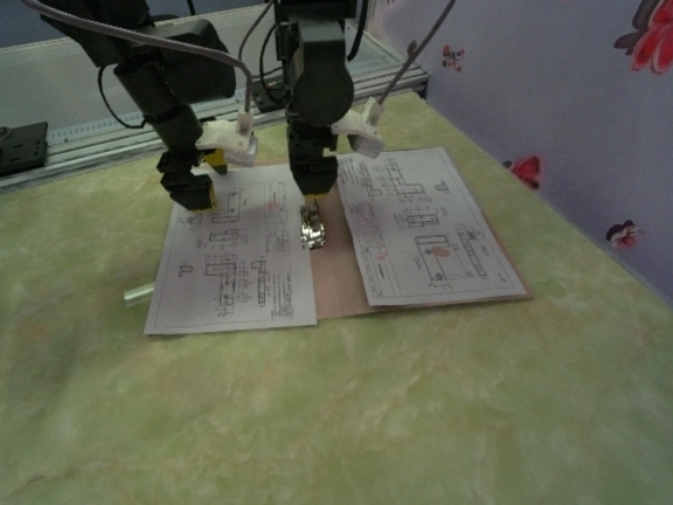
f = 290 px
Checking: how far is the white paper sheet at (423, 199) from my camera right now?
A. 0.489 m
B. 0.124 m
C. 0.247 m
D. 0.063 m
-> A
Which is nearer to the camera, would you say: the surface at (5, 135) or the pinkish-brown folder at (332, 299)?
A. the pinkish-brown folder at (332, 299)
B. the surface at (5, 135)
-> A
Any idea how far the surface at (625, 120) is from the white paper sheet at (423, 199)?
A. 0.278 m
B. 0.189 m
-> A
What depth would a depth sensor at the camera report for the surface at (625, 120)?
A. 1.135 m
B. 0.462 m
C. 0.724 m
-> B
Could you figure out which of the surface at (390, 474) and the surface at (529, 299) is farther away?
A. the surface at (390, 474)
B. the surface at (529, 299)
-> B
